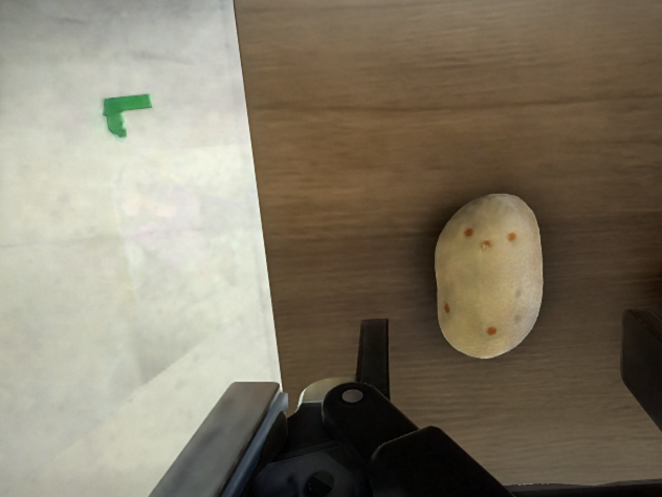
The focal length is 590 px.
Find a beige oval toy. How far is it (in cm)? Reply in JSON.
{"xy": [485, 238], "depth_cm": 19.6}
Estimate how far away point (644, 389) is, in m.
0.15
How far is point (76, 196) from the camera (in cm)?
93.7
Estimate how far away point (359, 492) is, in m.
0.11
